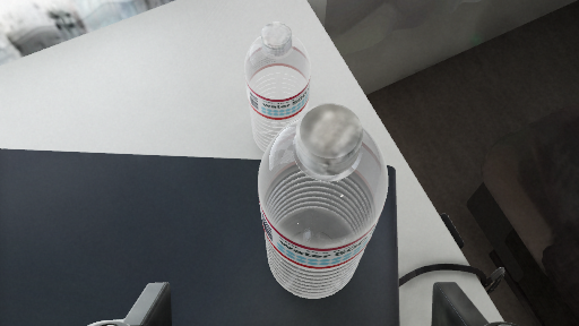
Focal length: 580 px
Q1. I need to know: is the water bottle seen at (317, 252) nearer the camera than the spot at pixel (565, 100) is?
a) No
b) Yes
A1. b

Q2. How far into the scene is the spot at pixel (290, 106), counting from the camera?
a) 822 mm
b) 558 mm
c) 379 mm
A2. b

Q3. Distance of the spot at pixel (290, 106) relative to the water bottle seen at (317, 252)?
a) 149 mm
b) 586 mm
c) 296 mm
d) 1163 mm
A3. c

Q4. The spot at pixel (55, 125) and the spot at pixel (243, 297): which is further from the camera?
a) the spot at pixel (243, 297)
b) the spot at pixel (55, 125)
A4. b

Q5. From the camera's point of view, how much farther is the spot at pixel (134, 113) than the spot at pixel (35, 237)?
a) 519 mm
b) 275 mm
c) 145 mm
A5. b

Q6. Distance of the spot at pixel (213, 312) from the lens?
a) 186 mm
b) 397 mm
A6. b

